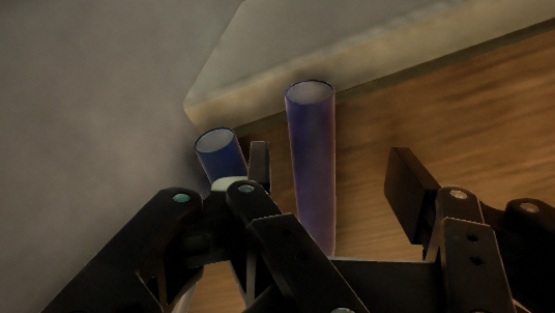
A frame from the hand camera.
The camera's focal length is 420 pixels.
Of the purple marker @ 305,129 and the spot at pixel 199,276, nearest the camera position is the spot at pixel 199,276.
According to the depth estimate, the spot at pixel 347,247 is 8.8in from the camera.
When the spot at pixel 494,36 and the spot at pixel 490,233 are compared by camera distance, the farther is the spot at pixel 494,36.
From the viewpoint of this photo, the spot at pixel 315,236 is 7.7in away.
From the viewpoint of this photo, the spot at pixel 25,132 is 4.6in away.
